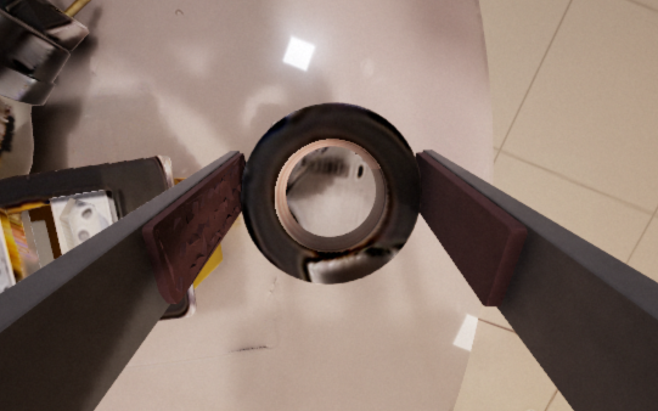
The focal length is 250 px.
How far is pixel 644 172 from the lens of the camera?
92.9cm

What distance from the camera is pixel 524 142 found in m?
0.909

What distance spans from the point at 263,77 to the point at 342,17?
5.7cm

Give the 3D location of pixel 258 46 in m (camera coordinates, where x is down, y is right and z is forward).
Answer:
(-0.095, -0.042, 0.141)

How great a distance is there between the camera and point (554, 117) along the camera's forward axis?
0.894m

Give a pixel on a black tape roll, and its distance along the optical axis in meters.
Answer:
[315, 127], 0.084 meters

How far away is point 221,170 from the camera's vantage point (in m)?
0.075

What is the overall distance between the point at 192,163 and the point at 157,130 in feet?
0.095

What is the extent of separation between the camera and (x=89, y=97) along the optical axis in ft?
0.477

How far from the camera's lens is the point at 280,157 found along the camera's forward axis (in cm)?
8.5

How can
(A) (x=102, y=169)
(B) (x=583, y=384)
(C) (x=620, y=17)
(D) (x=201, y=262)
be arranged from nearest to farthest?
(B) (x=583, y=384) < (D) (x=201, y=262) < (A) (x=102, y=169) < (C) (x=620, y=17)

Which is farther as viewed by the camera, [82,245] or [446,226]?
[446,226]

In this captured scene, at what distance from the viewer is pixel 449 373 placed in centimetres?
17.6

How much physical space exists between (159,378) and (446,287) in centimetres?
20.2

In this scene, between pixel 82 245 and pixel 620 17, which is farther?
pixel 620 17

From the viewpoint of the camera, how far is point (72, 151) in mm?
151

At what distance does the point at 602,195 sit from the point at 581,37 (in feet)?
1.849

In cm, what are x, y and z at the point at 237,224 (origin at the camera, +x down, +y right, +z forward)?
(1.1, -5.9, 15.9)
